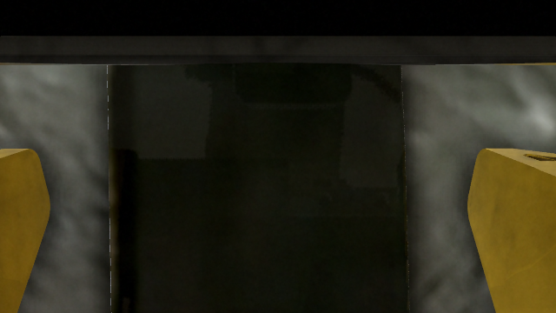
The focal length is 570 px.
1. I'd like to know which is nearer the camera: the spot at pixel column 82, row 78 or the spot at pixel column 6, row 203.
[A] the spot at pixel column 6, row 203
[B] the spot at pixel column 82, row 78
[A] the spot at pixel column 6, row 203
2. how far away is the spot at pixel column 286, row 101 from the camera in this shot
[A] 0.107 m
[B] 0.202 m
[A] 0.107 m
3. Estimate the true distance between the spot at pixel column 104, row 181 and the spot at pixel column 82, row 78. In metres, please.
0.021 m
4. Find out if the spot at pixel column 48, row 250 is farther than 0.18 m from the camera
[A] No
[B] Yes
[A] No
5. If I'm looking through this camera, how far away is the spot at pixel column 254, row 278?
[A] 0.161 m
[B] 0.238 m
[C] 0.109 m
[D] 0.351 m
[C] 0.109 m
